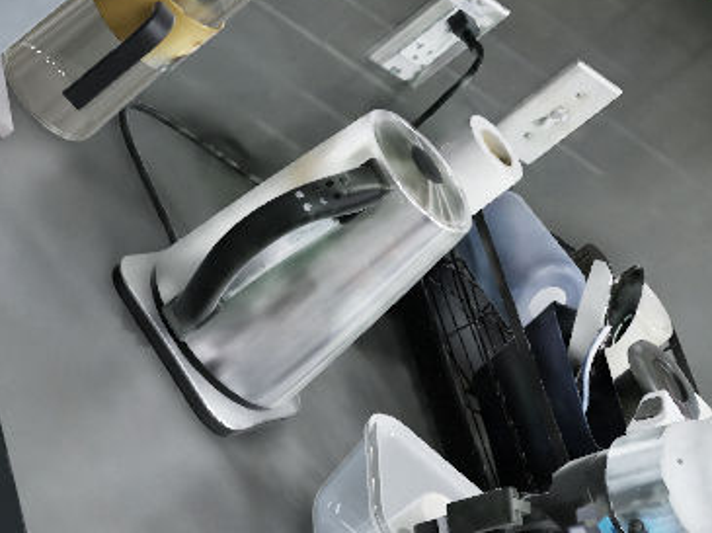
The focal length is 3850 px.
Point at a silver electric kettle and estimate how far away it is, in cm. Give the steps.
Location: (346, 225)
Opposite edges: (185, 355), (448, 167)
Apparent span = √((448 − 185)² + (355 − 167)²) = 323 px
Real span ≈ 25.0 cm
Distance from the camera = focal length × real span / apparent span = 3850 × 25.0 / 323 = 298.0 cm
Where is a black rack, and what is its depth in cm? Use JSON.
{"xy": [554, 442], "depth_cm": 318.8}
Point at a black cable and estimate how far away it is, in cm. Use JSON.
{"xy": [166, 223], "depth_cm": 314.0}
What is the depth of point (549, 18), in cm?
331.9
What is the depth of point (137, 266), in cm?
302.4
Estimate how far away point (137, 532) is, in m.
2.783
